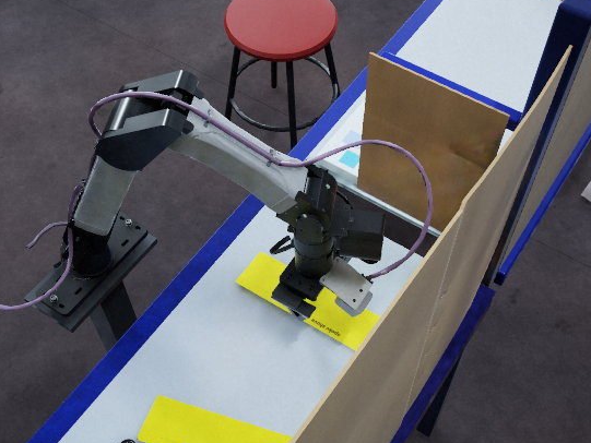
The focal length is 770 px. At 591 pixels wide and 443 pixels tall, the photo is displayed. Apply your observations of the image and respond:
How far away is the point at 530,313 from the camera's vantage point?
6.819 ft

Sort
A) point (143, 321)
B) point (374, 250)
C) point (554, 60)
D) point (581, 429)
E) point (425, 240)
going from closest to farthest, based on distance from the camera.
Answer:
point (554, 60)
point (374, 250)
point (143, 321)
point (581, 429)
point (425, 240)

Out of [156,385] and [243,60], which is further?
[243,60]

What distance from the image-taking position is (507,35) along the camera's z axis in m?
1.628

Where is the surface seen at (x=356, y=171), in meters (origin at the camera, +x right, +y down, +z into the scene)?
(0.110, -0.089, 1.390)

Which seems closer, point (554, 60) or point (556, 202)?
point (554, 60)

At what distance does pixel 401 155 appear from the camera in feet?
3.794

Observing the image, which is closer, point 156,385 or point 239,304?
point 156,385

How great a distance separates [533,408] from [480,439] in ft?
0.541

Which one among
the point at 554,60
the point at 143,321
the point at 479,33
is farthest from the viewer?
the point at 479,33

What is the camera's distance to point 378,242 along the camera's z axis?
105.4 cm

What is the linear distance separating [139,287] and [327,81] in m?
0.958

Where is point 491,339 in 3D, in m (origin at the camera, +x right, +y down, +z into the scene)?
(0.518, 0.314, 2.034)

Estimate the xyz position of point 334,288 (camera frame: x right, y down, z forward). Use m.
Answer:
(0.058, 0.098, 1.129)

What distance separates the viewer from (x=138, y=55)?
267.0 cm

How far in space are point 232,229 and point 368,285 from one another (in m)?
0.311

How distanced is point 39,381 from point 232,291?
940 millimetres

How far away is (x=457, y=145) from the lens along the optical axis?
1071mm

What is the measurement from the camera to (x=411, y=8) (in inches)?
110.33

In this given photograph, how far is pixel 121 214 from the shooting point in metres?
1.314

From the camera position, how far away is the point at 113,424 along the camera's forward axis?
3.759ft

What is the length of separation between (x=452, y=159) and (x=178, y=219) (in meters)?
1.305

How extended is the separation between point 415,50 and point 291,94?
1.974 ft
